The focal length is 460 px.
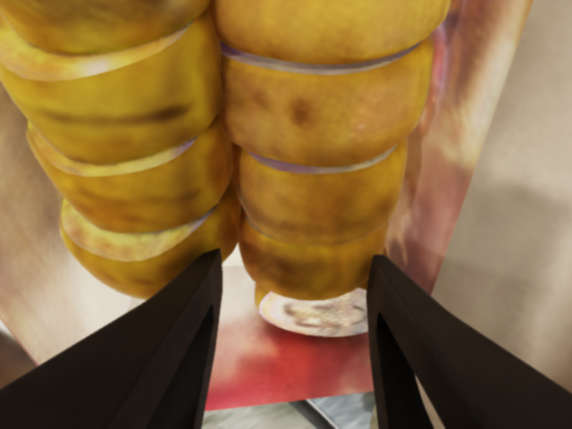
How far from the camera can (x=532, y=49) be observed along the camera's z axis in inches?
3.07

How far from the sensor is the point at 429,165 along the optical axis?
0.11 meters

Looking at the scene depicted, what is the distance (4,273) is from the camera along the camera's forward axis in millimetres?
105

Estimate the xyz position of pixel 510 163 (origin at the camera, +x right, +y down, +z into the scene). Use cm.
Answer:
(4.4, -1.0, 9.0)

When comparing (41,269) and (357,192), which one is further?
(41,269)

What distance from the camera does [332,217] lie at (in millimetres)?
99

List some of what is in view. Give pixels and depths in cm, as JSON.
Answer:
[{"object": "golden sushi slice", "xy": [147, 101], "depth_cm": 7.8}]

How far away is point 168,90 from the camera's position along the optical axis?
3.11 inches

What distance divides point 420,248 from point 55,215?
0.321 feet

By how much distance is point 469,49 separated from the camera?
0.298ft

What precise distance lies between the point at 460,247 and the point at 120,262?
7.8 cm

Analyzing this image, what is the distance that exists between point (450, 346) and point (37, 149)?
0.09 metres

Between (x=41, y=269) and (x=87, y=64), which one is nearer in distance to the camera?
(x=87, y=64)

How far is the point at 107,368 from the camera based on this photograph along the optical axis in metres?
0.06

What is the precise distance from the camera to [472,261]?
0.355 feet

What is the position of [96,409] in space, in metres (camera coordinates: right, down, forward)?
(-0.022, 0.022, 0.053)

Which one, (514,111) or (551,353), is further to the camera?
(551,353)

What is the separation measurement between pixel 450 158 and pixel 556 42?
34 millimetres
